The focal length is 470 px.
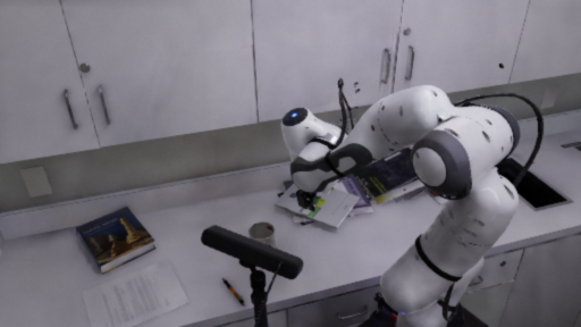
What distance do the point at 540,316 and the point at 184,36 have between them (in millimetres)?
1819

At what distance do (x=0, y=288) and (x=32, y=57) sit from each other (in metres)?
0.818

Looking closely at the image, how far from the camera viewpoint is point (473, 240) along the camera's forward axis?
0.831m

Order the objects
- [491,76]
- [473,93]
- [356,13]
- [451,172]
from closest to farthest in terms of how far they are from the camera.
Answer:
[451,172] → [356,13] → [491,76] → [473,93]

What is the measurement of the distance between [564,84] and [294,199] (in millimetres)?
1383

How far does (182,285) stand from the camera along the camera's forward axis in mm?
1515

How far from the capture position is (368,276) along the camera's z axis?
1535mm

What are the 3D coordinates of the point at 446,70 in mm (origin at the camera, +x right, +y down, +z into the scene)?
(505, -300, 1528)

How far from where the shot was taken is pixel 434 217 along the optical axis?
1778 millimetres

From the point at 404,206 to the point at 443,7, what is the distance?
2.510 feet

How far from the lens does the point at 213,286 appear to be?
150.9 cm

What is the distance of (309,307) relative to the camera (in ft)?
4.961

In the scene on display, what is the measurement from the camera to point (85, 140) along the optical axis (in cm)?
128.7

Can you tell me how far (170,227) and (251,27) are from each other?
84.8 cm

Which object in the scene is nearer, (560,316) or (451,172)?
(451,172)

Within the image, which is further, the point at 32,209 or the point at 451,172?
the point at 32,209

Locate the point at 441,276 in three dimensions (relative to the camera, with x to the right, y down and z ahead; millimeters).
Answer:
(292, 218, 909)

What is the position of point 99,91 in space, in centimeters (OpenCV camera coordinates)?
(-48.7, -18.4, 120.2)

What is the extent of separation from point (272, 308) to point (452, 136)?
3.003 feet

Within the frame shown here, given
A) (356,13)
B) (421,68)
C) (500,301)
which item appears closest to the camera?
(356,13)

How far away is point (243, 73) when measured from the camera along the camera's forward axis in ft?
4.331

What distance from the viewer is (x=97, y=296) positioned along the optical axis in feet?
4.850

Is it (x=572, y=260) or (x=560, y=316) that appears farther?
(x=560, y=316)
